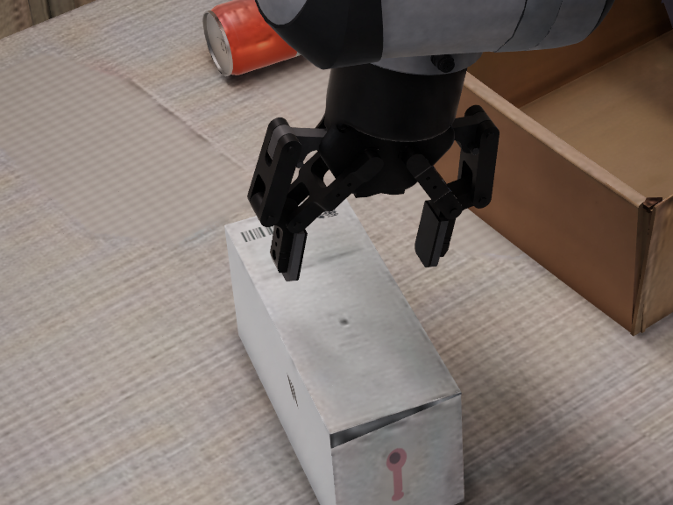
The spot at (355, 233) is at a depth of 114 centimetres.
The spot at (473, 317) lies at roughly 122 centimetres from the camera.
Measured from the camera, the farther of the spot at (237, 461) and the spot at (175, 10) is the spot at (175, 10).
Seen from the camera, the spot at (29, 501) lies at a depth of 112 centimetres.
